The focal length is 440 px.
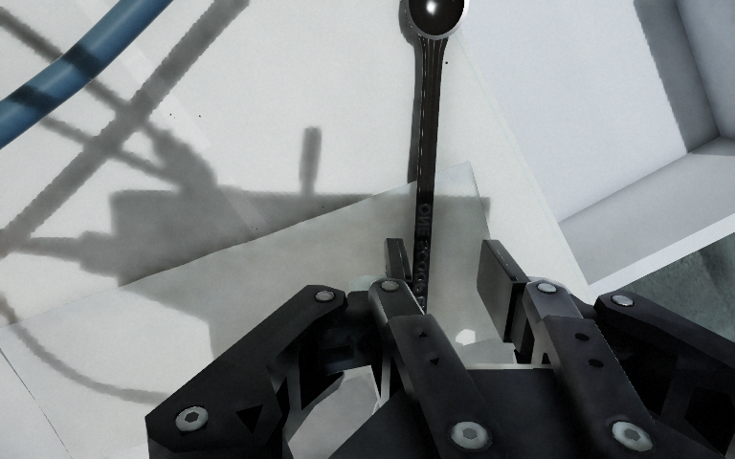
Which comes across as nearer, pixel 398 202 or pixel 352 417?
pixel 398 202

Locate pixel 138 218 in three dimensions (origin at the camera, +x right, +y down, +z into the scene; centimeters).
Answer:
(-9.5, -0.5, 18.2)

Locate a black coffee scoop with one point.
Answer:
[441, 13]

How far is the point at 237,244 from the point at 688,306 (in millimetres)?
1366

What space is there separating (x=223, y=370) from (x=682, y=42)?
374 mm

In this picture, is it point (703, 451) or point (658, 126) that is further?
point (658, 126)

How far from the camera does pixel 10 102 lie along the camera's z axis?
0.110m

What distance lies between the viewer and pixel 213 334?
20.0 centimetres

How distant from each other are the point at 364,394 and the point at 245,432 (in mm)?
149

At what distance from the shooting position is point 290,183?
177mm

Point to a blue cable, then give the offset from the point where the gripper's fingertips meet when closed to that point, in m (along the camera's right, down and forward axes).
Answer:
[54,82], offset (-0.107, -0.050, -0.059)

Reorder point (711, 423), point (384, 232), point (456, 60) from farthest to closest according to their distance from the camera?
point (384, 232)
point (456, 60)
point (711, 423)

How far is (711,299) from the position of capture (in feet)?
3.851

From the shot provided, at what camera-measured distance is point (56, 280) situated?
193 millimetres

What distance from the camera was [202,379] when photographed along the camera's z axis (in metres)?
0.086

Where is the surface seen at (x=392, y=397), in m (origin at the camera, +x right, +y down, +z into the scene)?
(0.005, 0.034, 0.089)

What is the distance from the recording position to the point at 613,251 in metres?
0.293

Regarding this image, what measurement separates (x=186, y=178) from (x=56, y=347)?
106 millimetres

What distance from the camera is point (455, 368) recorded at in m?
0.084
